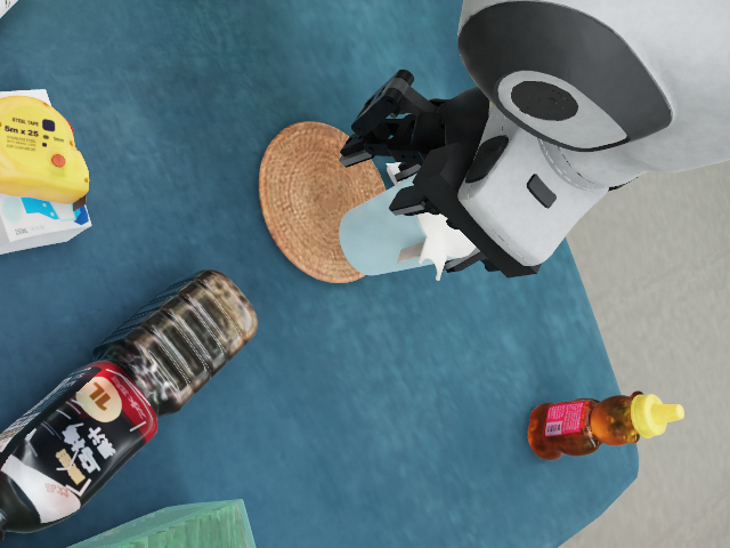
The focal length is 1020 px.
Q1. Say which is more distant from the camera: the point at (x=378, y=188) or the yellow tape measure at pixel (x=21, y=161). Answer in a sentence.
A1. I think the point at (x=378, y=188).

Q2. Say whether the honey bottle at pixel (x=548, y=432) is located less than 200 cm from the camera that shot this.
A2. Yes.

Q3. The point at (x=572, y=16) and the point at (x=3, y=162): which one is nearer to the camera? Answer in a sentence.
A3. The point at (x=572, y=16) is the nearer one.

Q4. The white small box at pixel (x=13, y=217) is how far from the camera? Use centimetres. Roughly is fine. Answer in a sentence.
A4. Its depth is about 70 cm.

